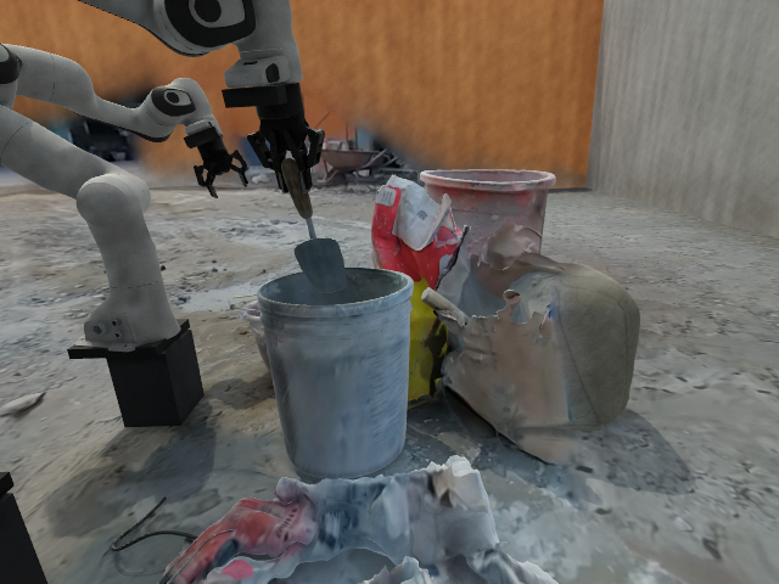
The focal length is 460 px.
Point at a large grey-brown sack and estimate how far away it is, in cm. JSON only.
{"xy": [562, 335], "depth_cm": 91.9}
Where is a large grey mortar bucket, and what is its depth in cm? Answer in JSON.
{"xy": [325, 368], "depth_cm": 82.4}
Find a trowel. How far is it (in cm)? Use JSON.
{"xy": [328, 265], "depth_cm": 90.2}
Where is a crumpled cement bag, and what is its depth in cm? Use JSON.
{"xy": [410, 529], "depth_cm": 67.3}
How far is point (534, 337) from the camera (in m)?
0.913
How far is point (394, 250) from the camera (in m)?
1.095
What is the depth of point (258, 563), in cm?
70.0
